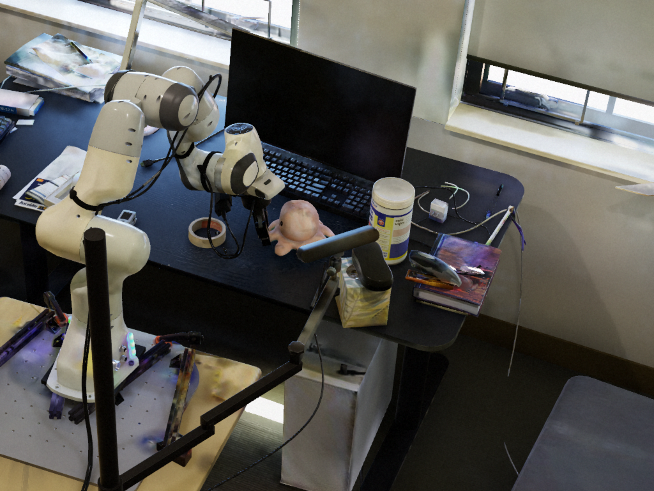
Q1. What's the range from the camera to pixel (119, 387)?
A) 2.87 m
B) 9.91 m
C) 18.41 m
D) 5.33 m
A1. A) 2.87 m

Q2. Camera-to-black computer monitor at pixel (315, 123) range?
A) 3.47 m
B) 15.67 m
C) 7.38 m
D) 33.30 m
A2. A) 3.47 m

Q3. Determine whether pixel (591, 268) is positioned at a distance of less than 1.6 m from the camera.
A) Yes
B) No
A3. B) No

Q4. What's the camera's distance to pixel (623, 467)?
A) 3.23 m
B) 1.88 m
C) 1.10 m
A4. A) 3.23 m

